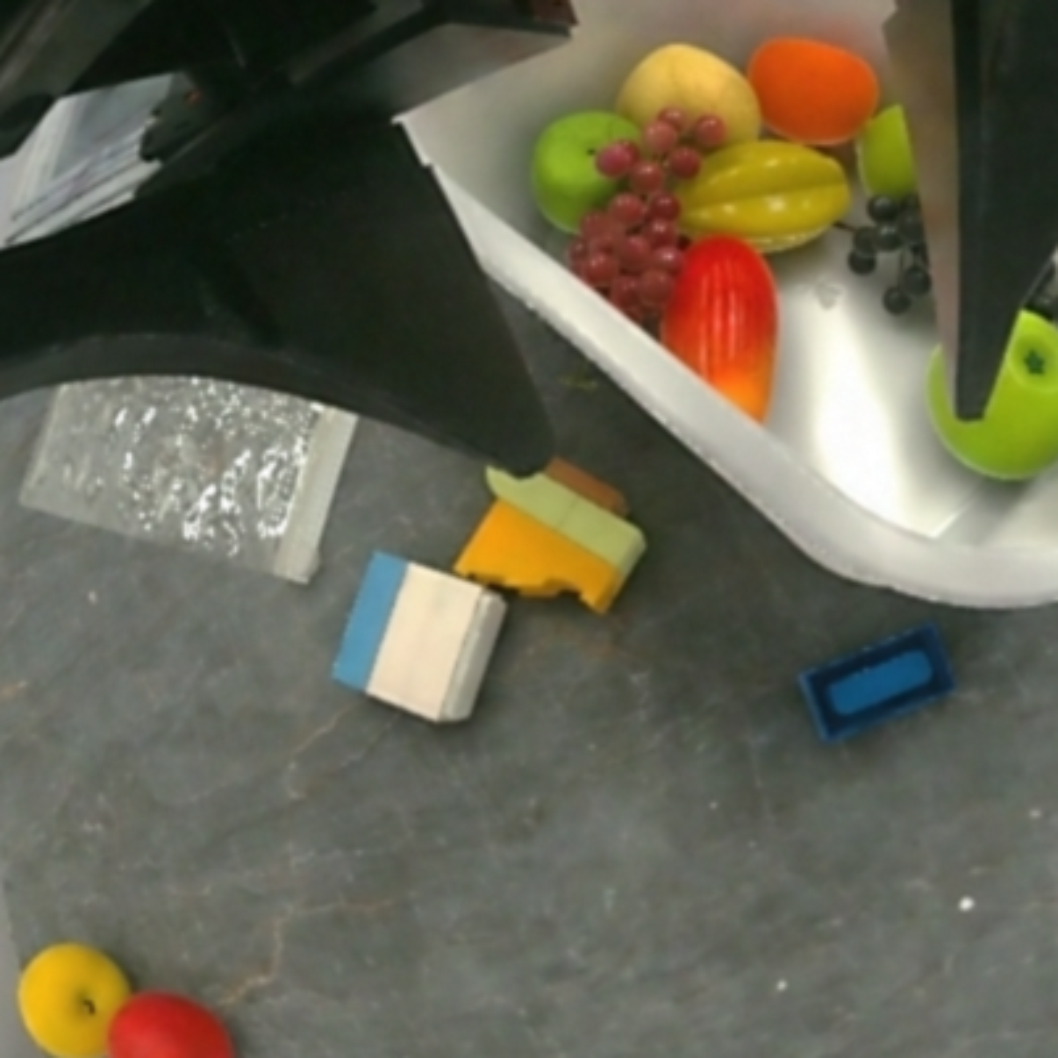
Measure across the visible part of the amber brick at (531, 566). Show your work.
True span ≈ 7.0 cm
Endpoints: (476, 533), (605, 611)
Span in the image = √((605 - 476)² + (611 - 533)²) = 151 px
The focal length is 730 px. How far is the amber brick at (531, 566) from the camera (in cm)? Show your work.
Distance = focal length × true span / span in the image = 730 × 7.0 / 151 = 33.8 cm
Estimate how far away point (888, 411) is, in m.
0.328
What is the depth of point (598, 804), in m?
0.338
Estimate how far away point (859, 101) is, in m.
0.288
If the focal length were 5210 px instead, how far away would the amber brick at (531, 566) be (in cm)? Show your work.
Distance = focal length × true span / span in the image = 5210 × 7.0 / 151 = 241.5 cm
